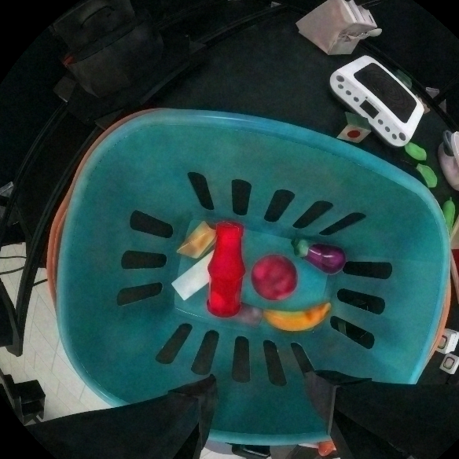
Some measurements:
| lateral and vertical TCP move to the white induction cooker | Right by 195 millimeters; up by 255 millimeters |
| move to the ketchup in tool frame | Left by 18 millimeters; up by 48 millimeters; forward by 68 millimeters |
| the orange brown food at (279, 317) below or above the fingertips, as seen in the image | Above |
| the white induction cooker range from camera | 204 millimeters |
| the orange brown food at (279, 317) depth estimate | 189 millimeters |
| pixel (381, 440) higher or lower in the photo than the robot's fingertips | Lower |
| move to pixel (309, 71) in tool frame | Right by 96 millimeters; up by 339 millimeters; forward by 159 millimeters |
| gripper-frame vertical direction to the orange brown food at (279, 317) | Down |
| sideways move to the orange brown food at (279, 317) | Right by 26 millimeters |
